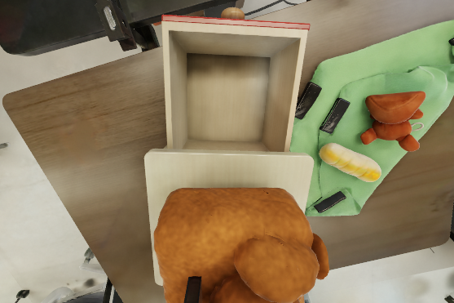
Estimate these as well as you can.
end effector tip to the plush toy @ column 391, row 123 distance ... 0.26 metres
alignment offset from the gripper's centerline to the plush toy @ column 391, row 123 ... 0.21 metres to the right, 0.07 metres up
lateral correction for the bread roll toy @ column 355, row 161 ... right
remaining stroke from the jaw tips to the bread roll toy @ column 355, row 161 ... 0.15 metres
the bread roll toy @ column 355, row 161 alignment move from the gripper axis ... 0.18 metres to the right, 0.02 metres up
